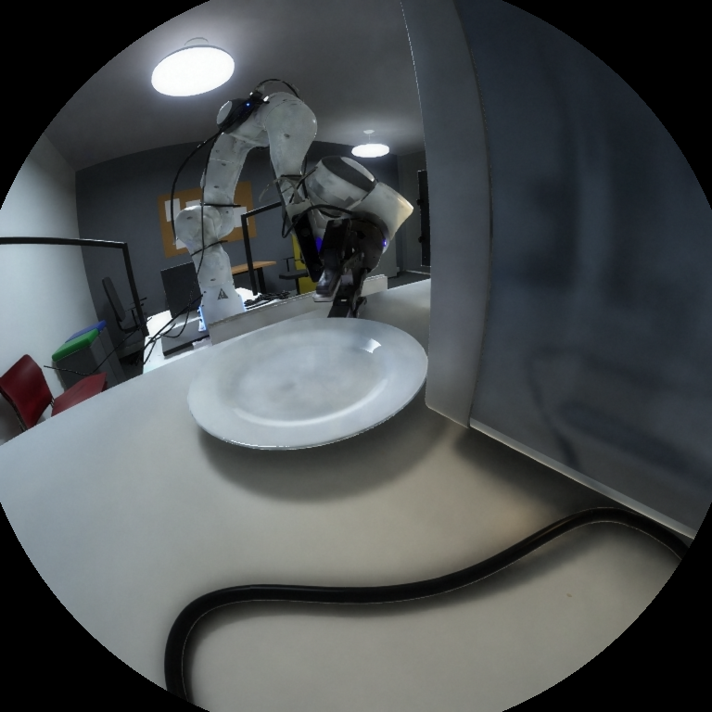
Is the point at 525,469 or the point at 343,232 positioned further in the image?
the point at 343,232

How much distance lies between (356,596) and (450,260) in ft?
0.430

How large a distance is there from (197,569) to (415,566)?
0.093 m

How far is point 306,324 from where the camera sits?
279 millimetres

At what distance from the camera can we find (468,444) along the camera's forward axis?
0.445ft

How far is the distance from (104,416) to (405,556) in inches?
10.90

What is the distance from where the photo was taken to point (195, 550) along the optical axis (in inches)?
3.25

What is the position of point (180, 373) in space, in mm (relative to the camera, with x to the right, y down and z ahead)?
(-186, 18, 238)

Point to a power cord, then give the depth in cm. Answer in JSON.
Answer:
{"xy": [290, 591], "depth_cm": 6.7}

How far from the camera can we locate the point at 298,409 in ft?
0.558

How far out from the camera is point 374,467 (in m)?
0.129

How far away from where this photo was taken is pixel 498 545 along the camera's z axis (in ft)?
0.262

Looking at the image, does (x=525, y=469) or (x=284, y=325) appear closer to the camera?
(x=525, y=469)

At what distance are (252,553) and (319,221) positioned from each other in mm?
401

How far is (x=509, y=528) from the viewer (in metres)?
0.085

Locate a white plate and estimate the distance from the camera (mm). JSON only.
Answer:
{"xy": [315, 382], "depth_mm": 199}

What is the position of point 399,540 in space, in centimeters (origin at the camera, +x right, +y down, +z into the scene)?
(1.8, 7.7, 9.1)

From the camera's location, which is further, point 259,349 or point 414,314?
point 414,314

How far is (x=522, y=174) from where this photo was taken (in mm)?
60
